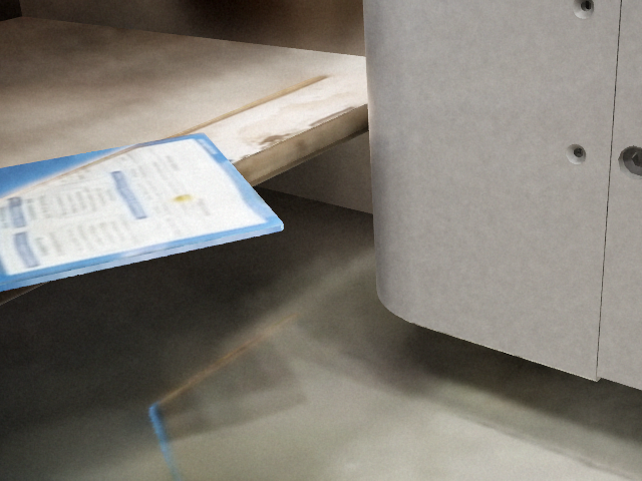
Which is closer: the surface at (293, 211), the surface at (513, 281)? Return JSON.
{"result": "surface at (513, 281)"}
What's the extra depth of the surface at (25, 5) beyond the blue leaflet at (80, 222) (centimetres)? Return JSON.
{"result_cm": 53.0}
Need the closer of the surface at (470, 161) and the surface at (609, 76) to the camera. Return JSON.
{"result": "surface at (609, 76)"}
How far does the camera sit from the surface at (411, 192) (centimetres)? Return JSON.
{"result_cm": 46.8}
